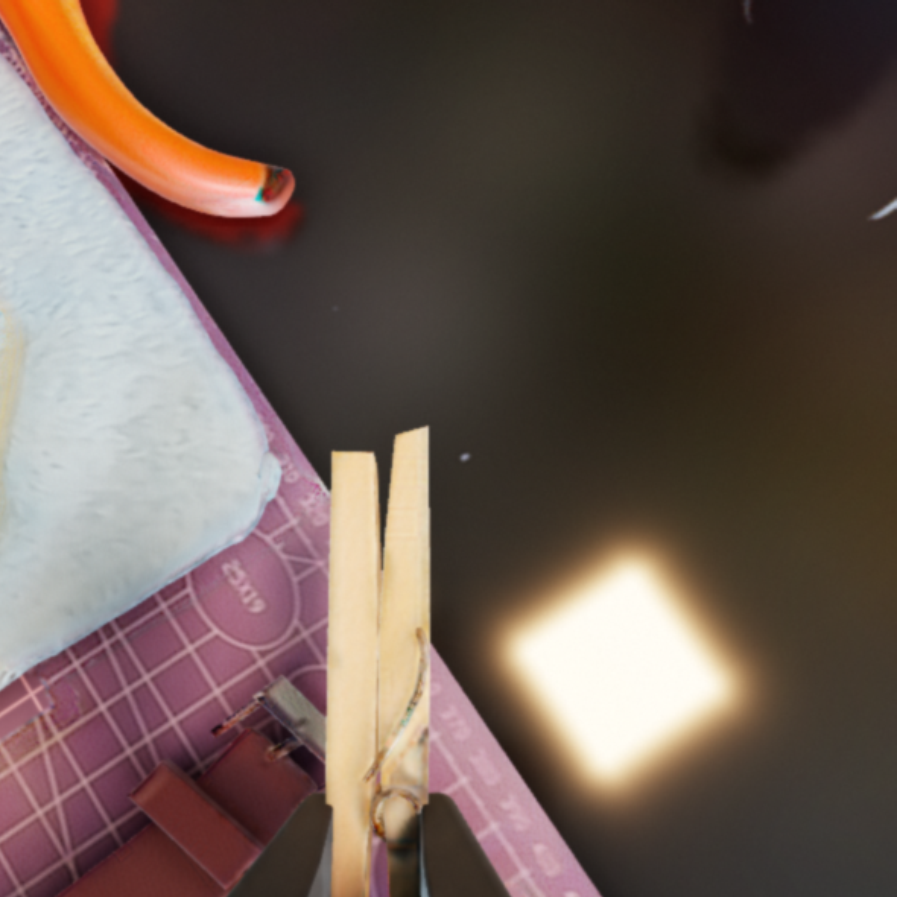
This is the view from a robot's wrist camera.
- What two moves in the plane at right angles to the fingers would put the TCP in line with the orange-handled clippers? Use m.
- Left 0.054m; up 0.069m.
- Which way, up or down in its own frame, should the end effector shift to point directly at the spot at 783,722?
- Down.
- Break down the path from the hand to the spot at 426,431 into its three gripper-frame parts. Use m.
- Right 0.005m; up 0.041m; forward 0.017m.
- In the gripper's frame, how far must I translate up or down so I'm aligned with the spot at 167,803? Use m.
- Down 0.044m.
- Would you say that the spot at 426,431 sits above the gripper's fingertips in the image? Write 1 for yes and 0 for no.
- 1.
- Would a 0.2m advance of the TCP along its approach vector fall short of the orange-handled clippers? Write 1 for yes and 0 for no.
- 0
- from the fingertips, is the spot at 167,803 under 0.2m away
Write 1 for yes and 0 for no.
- 1
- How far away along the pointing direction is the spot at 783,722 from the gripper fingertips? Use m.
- 0.071m.
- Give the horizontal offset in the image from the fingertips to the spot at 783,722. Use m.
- Right 0.076m.
